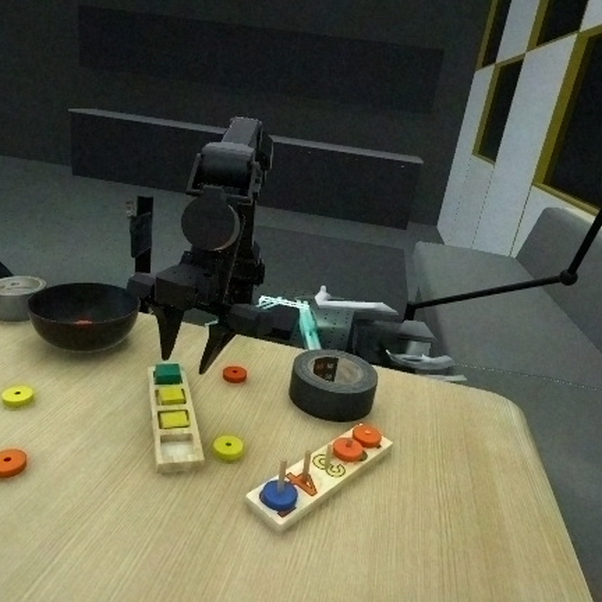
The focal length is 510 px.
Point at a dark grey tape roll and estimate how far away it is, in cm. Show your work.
Location: (325, 386)
Edges: (291, 377), (374, 393)
Size in pixels = √((374 - 291)² + (393 - 377)²) = 85 px
Physical size ≈ 11.9 cm
Distance = focal length × physical size / size in pixels = 510 × 11.9 / 85 = 71.4 cm
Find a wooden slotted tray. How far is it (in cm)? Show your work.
Location: (177, 442)
Edges: (152, 420), (194, 416)
Size in pixels = √((194 - 152)² + (420 - 416)²) = 42 px
Physical size ≈ 5.3 cm
Distance = focal length × physical size / size in pixels = 510 × 5.3 / 42 = 64.4 cm
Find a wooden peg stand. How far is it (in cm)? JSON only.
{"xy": [319, 464], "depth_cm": 60.2}
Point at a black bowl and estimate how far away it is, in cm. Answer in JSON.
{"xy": [96, 305], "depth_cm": 89.7}
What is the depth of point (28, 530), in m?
0.482
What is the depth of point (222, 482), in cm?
57.3
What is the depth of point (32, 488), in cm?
53.1
